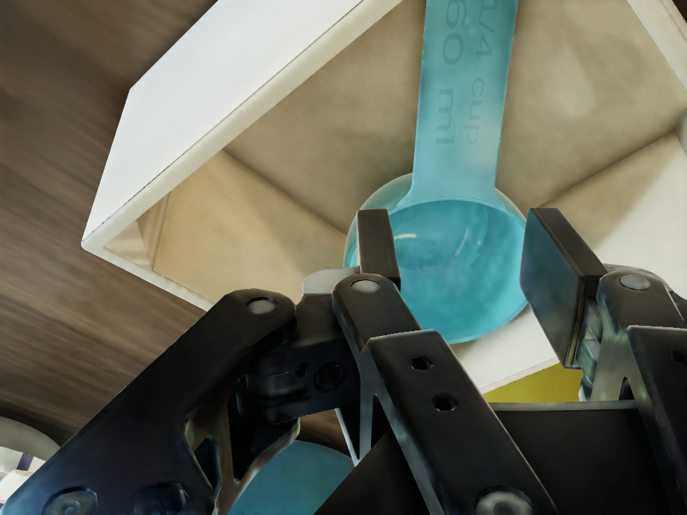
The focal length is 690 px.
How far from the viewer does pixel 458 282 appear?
245mm

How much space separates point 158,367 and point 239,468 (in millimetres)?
25

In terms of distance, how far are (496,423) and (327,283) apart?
0.194ft

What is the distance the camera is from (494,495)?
73 mm

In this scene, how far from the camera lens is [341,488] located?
86 millimetres

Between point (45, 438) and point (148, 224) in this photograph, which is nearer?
point (148, 224)

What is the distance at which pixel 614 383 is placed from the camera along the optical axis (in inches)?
4.27

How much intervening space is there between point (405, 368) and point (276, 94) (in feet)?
0.212

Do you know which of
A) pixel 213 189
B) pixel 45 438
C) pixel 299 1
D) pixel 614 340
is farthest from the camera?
pixel 45 438

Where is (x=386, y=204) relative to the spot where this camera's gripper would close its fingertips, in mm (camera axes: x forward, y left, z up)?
(30, 14, 12)

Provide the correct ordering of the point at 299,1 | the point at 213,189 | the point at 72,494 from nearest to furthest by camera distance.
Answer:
1. the point at 72,494
2. the point at 299,1
3. the point at 213,189

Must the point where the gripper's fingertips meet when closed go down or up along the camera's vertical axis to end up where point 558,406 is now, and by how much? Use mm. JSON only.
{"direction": "down", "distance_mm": 24}

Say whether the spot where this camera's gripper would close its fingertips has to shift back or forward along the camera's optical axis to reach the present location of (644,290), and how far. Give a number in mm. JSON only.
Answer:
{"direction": "back", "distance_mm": 48}

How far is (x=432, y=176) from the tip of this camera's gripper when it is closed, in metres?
0.027

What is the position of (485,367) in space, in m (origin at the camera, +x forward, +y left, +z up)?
(0.228, -0.047, -0.036)

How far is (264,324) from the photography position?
4.45 inches

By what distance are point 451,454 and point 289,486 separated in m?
0.292

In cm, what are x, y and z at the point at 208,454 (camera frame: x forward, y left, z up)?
(10.5, 2.0, -3.0)

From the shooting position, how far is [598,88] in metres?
0.205

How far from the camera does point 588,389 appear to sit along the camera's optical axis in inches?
5.27

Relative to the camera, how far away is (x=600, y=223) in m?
0.222

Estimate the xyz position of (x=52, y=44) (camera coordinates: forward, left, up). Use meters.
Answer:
(0.196, 0.082, 0.060)

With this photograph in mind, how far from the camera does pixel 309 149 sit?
0.728ft

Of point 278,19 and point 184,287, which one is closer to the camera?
point 278,19

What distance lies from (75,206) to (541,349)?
0.166 meters

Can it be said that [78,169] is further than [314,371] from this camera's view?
Yes

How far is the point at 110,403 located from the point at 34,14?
0.451ft
